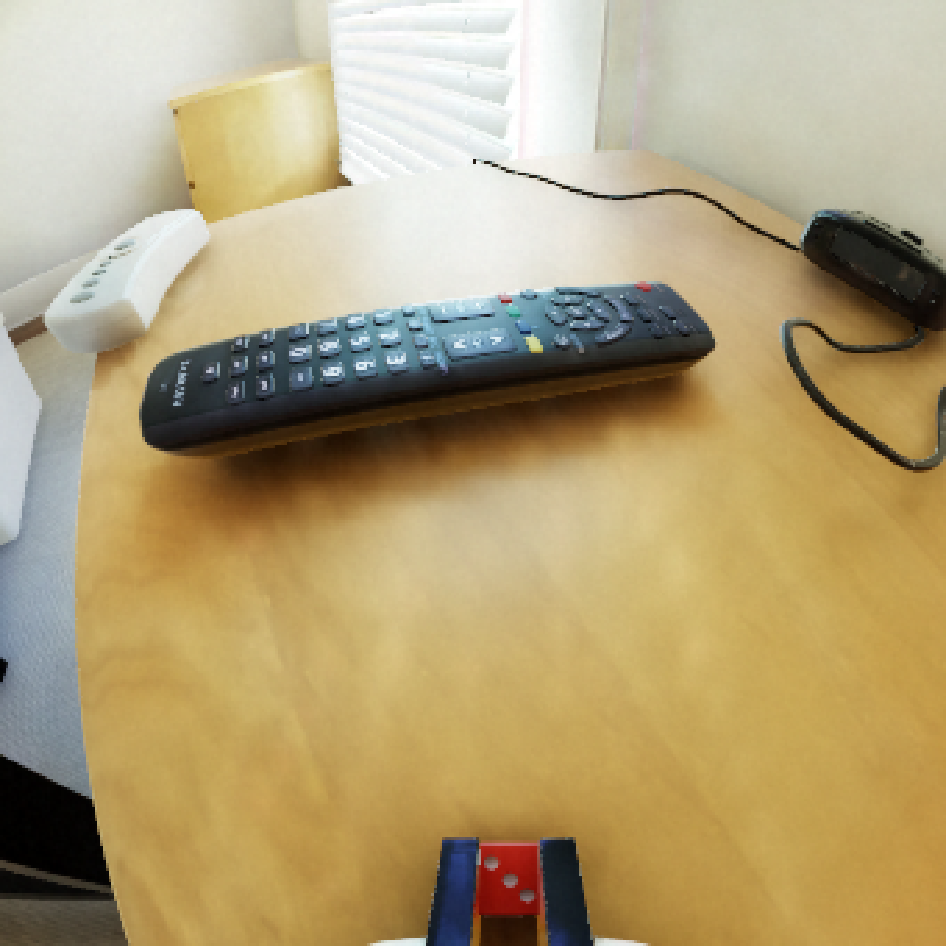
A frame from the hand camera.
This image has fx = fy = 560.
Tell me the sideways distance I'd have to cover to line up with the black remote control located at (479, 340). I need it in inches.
0.4 inches left
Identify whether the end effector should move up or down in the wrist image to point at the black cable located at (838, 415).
up
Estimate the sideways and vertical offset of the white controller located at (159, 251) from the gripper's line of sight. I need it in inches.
7.6 inches left, 7.4 inches up
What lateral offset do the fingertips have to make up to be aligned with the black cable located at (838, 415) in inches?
4.3 inches right
